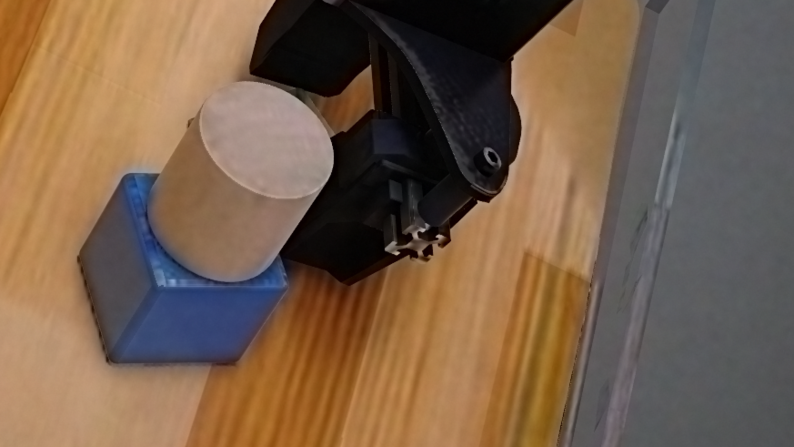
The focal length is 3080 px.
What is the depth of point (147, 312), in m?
0.62
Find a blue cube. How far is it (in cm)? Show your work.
Pixel: (159, 321)
Edge pixels: (88, 236), (250, 344)
Apparent span = sqrt((250 - 88)^2 + (344 - 236)^2) = 195 px
Real span ≈ 4.1 cm
Distance = focal length * real span / apparent span = 3080 * 4.1 / 195 = 64.8 cm
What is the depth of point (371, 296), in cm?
67.8
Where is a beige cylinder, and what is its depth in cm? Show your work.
Pixel: (234, 208)
Edge pixels: (182, 266), (295, 97)
Apparent span = sqrt((295 - 182)^2 + (266 - 97)^2) = 203 px
Real span ≈ 4.1 cm
Distance = focal length * real span / apparent span = 3080 * 4.1 / 203 = 62.2 cm
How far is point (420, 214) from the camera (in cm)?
62.0
